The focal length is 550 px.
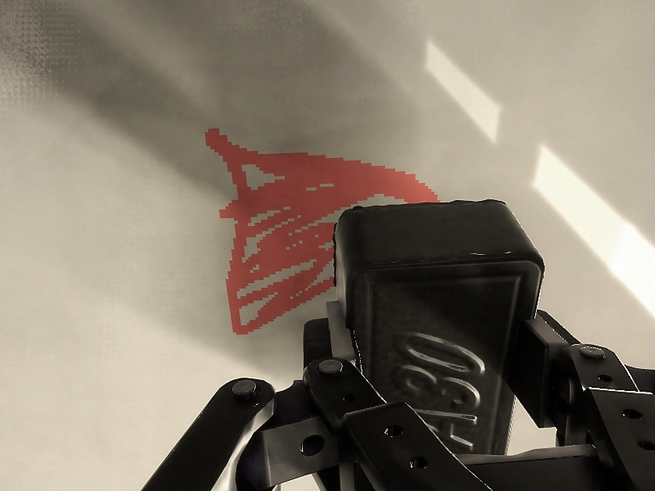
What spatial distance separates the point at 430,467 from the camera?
8.3 cm

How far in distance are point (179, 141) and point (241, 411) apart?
0.347 ft

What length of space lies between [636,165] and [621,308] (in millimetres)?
66

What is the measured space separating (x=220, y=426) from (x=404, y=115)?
11.8 cm

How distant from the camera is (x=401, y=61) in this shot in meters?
0.172

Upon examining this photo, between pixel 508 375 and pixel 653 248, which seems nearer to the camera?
pixel 508 375

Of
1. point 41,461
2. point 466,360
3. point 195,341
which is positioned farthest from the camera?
point 41,461

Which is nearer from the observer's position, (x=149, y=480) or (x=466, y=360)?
(x=149, y=480)

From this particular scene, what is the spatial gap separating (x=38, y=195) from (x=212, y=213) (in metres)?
0.059

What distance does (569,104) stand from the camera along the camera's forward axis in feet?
0.597

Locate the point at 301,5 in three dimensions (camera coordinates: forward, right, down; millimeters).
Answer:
(162, -8, -72)

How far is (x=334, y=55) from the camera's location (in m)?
0.170

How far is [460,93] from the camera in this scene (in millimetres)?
178

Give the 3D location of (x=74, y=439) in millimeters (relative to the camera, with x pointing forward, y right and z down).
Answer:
(255, -114, 87)

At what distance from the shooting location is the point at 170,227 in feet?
0.655

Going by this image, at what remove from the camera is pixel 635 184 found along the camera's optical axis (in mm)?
199

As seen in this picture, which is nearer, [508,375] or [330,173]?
[508,375]

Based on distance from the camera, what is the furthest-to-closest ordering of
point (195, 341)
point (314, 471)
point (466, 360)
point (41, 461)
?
point (41, 461), point (195, 341), point (466, 360), point (314, 471)

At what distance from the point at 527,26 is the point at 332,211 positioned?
8.7cm

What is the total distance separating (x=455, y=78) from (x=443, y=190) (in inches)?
1.57

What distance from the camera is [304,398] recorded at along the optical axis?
0.395 feet

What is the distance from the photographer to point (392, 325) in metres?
0.142

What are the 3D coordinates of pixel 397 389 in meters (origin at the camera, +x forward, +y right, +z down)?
(0.154, 0.019, 0.040)
